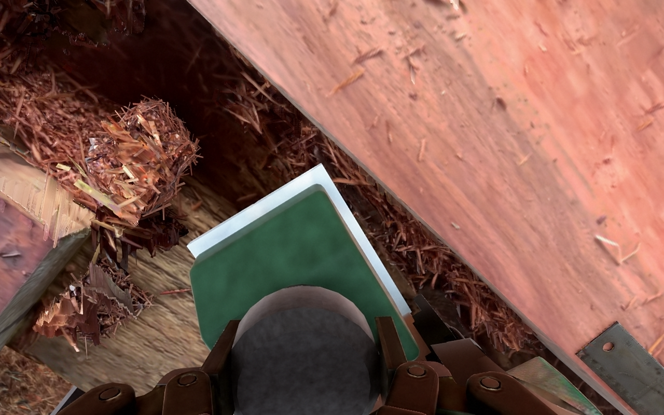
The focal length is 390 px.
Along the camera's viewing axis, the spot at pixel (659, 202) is 0.31 m out.
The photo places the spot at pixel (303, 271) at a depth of 0.17 m.
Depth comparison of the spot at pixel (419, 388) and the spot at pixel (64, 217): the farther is the spot at pixel (64, 217).
